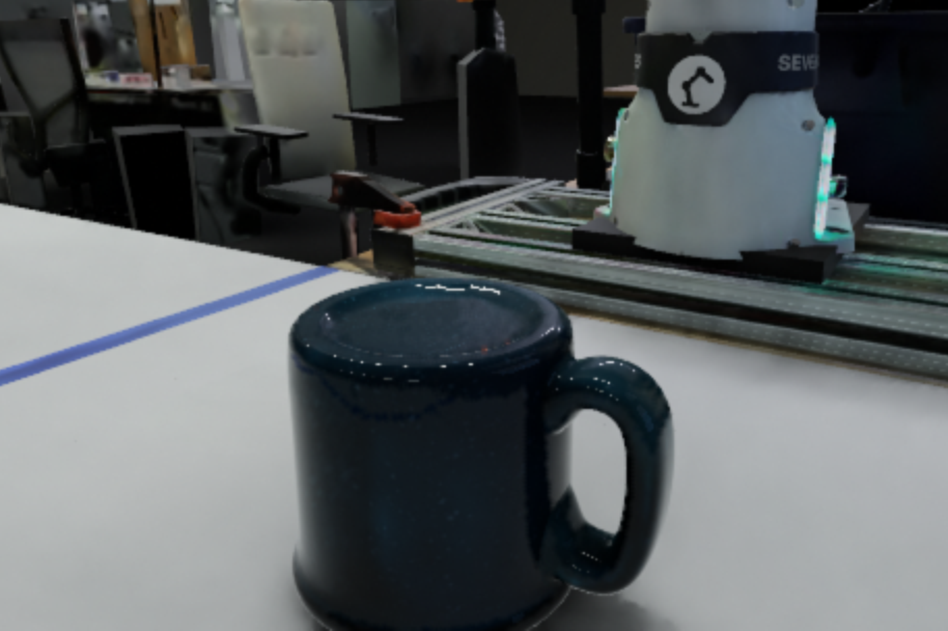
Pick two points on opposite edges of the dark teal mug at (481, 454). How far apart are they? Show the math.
True span ≈ 11.7 cm
Edge pixels: (293, 454), (674, 454)
Span in pixels = 674 - 293 = 381 px
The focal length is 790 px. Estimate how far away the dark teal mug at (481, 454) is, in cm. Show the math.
Distance from the camera = focal length · true span / span in pixels = 790 · 11.7 / 381 = 24.3 cm
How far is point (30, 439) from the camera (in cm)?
37.6
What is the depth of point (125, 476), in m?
0.343
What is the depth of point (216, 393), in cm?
42.4
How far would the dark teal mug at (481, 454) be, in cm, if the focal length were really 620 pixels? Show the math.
Distance from the camera = focal length · true span / span in pixels = 620 · 11.7 / 381 = 19.0 cm
